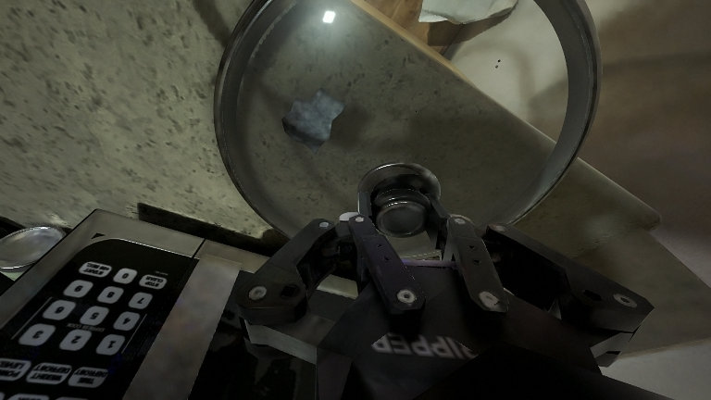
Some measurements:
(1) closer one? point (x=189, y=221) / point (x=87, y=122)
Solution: point (x=87, y=122)
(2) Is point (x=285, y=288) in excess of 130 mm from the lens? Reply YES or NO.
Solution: NO.
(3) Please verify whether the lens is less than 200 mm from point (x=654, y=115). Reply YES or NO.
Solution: NO.
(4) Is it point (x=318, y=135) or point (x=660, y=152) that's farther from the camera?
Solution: point (x=660, y=152)
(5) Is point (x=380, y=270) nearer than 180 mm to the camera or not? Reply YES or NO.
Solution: YES.
